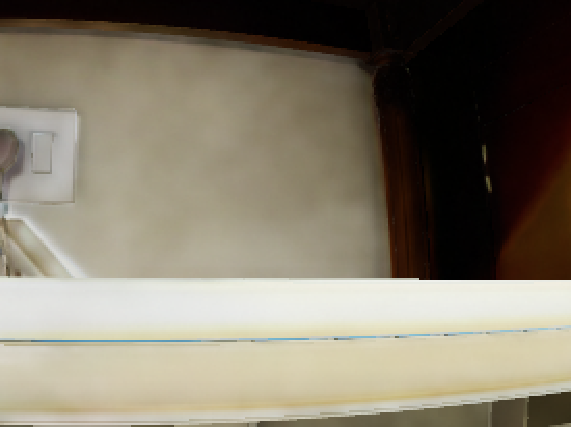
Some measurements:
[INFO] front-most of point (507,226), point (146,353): point (146,353)
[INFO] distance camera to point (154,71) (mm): 620
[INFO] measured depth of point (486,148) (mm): 612
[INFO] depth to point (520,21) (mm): 558
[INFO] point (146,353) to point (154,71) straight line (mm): 554
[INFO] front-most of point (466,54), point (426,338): point (426,338)
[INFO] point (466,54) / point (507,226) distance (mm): 196
